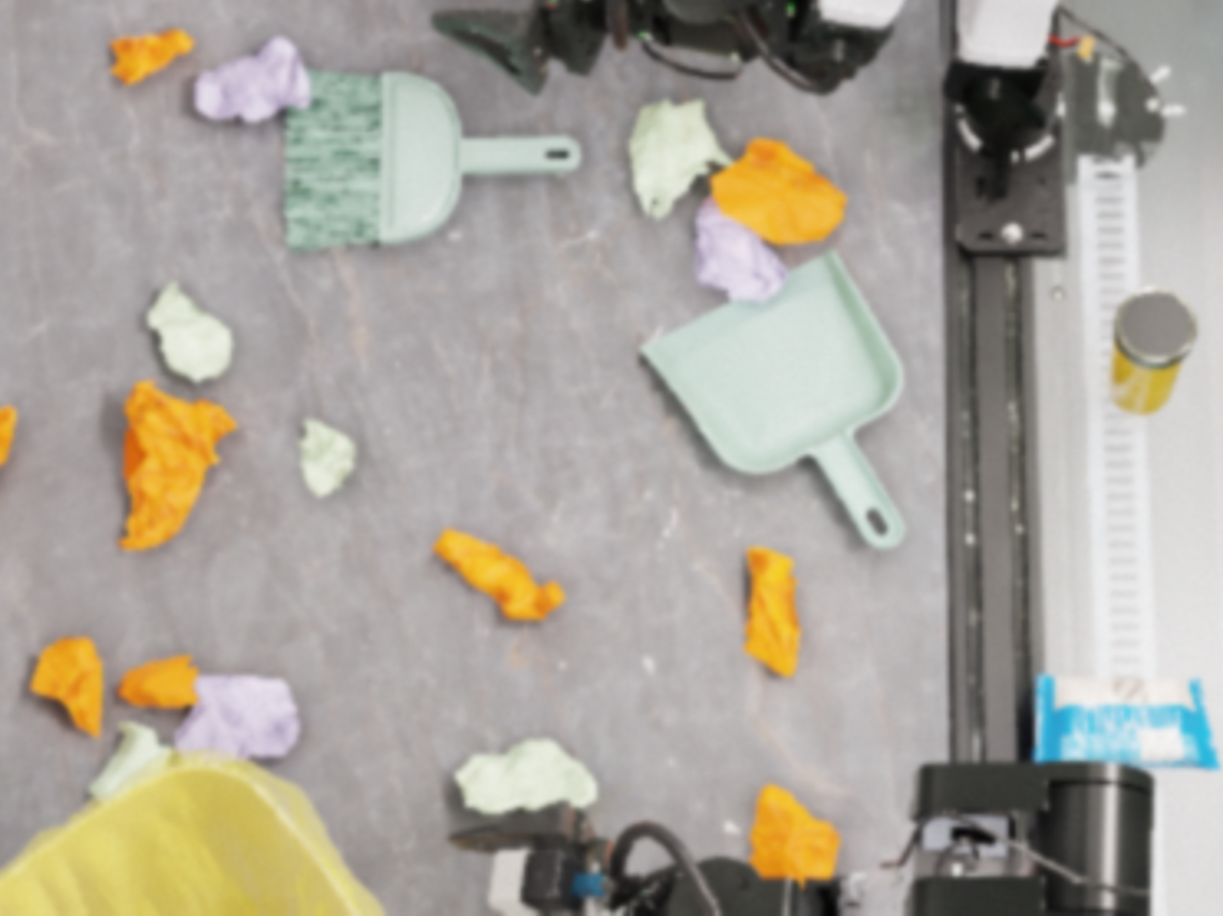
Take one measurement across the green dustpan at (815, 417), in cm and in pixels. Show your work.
Real size ≈ 13.0 cm
Edge pixels: (732, 467), (902, 366)
Size in the image = sqrt((902 - 732)^2 + (467 - 366)^2) = 198 px
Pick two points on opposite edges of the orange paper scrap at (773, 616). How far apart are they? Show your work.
Real size ≈ 7.2 cm
Edge pixels: (771, 668), (776, 553)
Size in the image = sqrt((776 - 771)^2 + (668 - 553)^2) = 115 px
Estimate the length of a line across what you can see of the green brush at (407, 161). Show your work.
Real size ≈ 19.4 cm
Edge pixels: (287, 161), (579, 161)
Size in the image = 579 - 287 = 292 px
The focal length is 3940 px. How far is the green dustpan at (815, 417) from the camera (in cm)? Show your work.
Depth = focal length * real size / size in the image = 3940 * 13.0 / 198 = 258.7 cm
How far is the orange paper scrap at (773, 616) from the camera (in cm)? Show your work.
Depth = focal length * real size / size in the image = 3940 * 7.2 / 115 = 246.7 cm
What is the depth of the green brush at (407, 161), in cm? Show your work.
Depth = focal length * real size / size in the image = 3940 * 19.4 / 292 = 261.8 cm
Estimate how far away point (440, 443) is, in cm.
253.7
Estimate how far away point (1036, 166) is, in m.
2.61
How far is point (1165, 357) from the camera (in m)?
2.45
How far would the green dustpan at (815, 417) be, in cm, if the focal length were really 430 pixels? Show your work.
Depth = focal length * real size / size in the image = 430 * 13.0 / 198 = 28.2 cm
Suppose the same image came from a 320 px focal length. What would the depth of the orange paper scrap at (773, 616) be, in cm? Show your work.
Depth = focal length * real size / size in the image = 320 * 7.2 / 115 = 20.0 cm
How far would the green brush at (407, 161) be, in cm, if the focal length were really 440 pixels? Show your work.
Depth = focal length * real size / size in the image = 440 * 19.4 / 292 = 29.2 cm
